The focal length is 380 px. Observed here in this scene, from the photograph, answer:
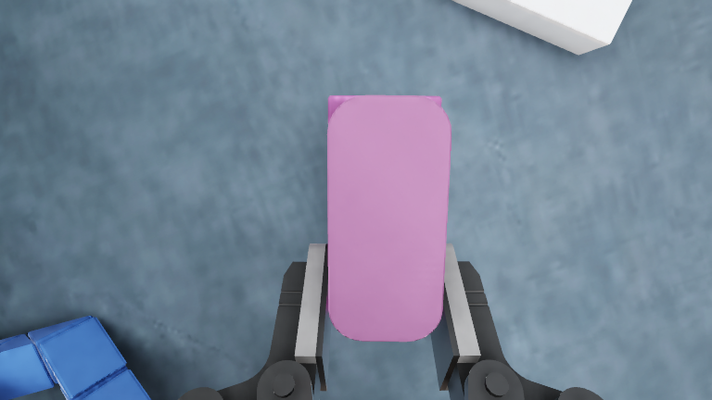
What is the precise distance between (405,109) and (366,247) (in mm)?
33

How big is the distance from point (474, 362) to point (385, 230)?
0.04 metres

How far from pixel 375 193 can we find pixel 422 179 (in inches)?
0.44

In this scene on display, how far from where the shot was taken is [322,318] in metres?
0.10

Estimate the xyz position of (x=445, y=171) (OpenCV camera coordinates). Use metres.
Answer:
(0.021, -0.007, 0.088)

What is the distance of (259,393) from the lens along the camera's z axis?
0.277 ft

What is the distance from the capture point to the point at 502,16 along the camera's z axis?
156mm

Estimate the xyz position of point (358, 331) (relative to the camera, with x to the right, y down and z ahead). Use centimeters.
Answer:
(0.1, 3.3, 9.6)

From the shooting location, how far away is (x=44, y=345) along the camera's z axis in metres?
0.18

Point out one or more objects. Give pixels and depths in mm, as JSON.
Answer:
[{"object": "pink block", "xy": [404, 211], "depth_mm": 90}]

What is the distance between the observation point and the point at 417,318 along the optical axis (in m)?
0.10

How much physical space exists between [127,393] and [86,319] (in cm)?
4.5

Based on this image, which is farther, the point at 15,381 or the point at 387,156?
the point at 15,381

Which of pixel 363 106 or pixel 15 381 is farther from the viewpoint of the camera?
pixel 15 381

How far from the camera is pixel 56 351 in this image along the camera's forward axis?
0.18 m

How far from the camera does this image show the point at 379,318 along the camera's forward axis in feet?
0.31

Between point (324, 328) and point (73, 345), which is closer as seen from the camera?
point (324, 328)

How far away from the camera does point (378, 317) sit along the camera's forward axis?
0.10m
